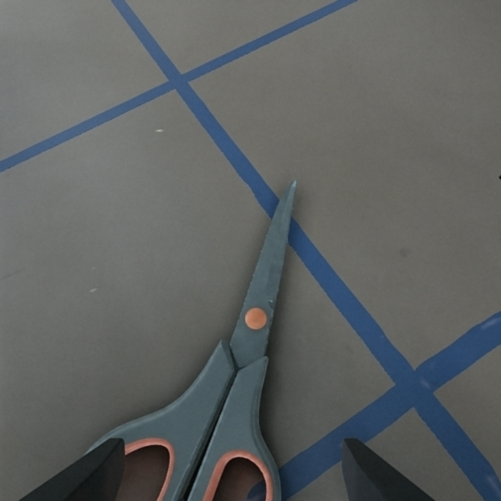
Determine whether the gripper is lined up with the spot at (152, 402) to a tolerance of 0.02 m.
Nope
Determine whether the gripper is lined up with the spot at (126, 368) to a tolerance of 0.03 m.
Nope
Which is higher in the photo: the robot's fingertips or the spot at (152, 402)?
The spot at (152, 402)
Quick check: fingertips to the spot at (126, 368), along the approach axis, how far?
Approximately 0.060 m
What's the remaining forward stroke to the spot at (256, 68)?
Approximately 0.168 m
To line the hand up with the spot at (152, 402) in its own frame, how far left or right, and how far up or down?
0.038 m to the left and 0.013 m down
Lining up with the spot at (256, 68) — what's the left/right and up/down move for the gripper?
0.009 m to the right and 0.171 m up
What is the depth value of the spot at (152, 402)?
Approximately 0.158 m
